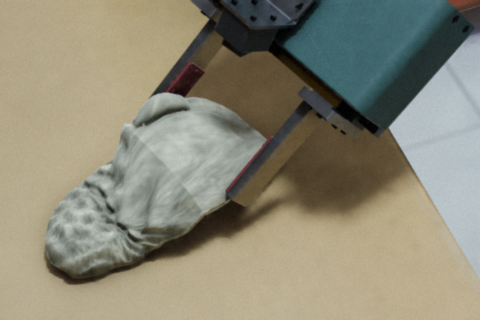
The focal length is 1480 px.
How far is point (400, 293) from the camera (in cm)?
79.7
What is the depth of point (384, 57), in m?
0.772
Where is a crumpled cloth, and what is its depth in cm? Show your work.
Location: (112, 230)
Endpoints: (82, 278), (222, 106)
Apparent size = sqrt((222 - 82)^2 + (278 - 106)^2) = 222 px
Physical size ≈ 13.0 cm
Distance from the camera = focal length * physical size / apparent size = 1480 * 13.0 / 222 = 86.7 cm
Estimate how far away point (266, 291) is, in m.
0.808
